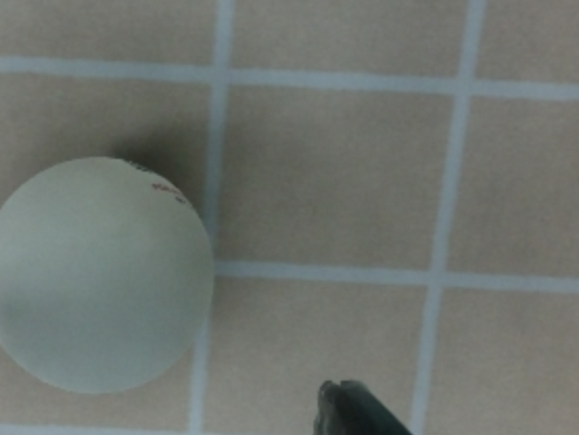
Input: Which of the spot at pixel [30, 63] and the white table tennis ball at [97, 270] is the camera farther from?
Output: The spot at pixel [30, 63]
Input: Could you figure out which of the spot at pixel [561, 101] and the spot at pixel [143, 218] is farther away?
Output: The spot at pixel [561, 101]
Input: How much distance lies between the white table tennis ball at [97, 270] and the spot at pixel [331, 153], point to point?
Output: 60 mm
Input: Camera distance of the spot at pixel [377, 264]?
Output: 141 mm
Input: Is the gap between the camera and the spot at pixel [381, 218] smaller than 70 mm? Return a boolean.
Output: False
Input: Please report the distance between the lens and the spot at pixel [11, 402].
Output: 130 mm
